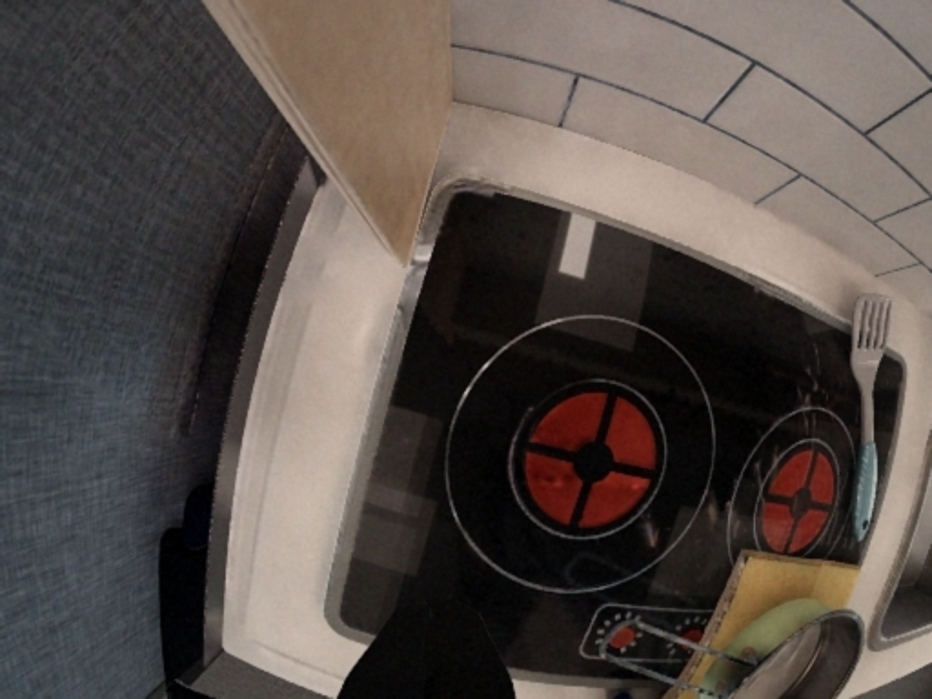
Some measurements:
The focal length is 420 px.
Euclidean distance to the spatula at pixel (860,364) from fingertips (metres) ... 0.219
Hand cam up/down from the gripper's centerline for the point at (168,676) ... down
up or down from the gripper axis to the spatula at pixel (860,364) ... up
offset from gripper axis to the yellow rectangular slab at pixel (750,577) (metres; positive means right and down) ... 0.130, 0.028
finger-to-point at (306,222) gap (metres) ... 0.153
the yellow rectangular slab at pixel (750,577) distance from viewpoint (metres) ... 0.132
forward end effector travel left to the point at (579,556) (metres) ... 0.057
